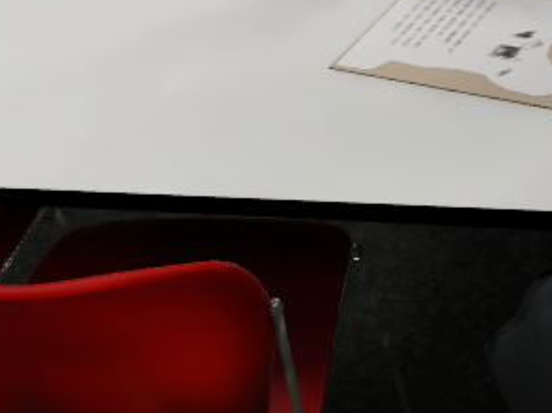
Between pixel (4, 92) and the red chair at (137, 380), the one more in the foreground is the red chair at (137, 380).
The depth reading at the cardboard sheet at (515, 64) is 158 centimetres.
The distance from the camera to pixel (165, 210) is 152 centimetres.
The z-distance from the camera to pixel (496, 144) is 147 centimetres.
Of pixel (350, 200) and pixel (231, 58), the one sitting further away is pixel (231, 58).
